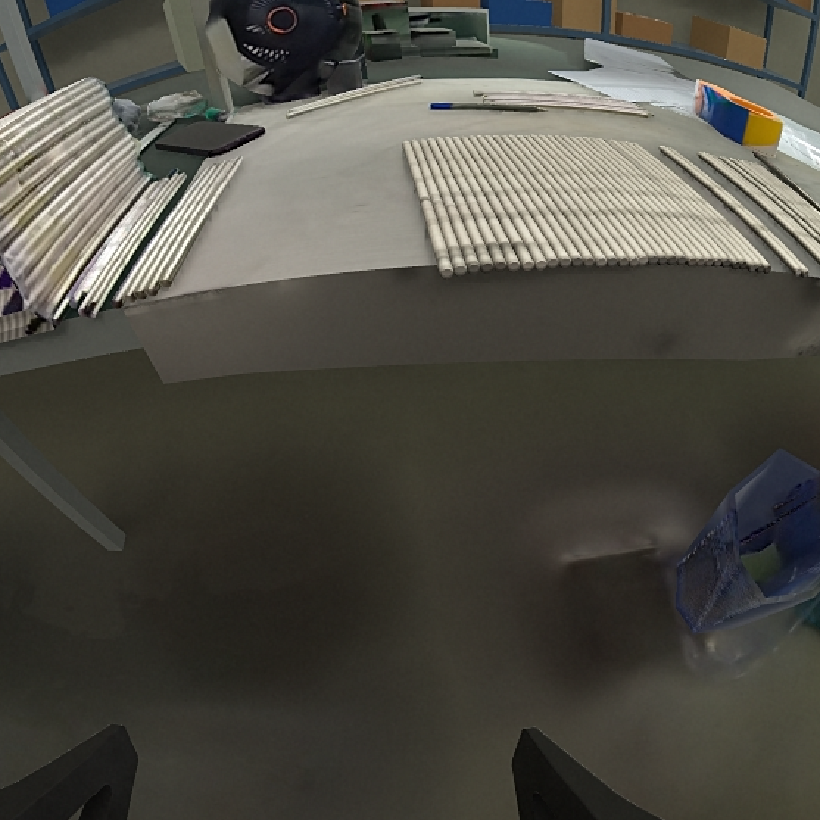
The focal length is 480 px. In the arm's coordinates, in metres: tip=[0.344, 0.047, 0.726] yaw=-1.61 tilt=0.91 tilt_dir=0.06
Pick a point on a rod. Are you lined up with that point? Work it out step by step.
Rod: at (596, 258)
Where the gripper would land if lowered straight down: (406, 742)
Error right in the picture ≈ 0.146 m
Error up in the picture ≈ 0.236 m
Picture right, in the arm's axes = (cos(yaw), sin(yaw)) = (cos(-1.61), sin(-1.61)) = (-0.039, -0.999)
Picture up, in the arm's axes = (-sin(yaw), cos(yaw)) = (0.999, -0.039)
Move = error right * picture right + error up * picture up = 0.146 * (-0.039, -0.999) + 0.236 * (0.999, -0.039) = (0.230, -0.155) m
New position = tip + move = (0.344, 0.047) + (0.230, -0.155) = (0.574, -0.108) m
Length of the move = sqrt(0.230^2 + (-0.155)^2) = 0.277 m
Lined up (within 0.02 m)? 0.277 >= 0.02, so no
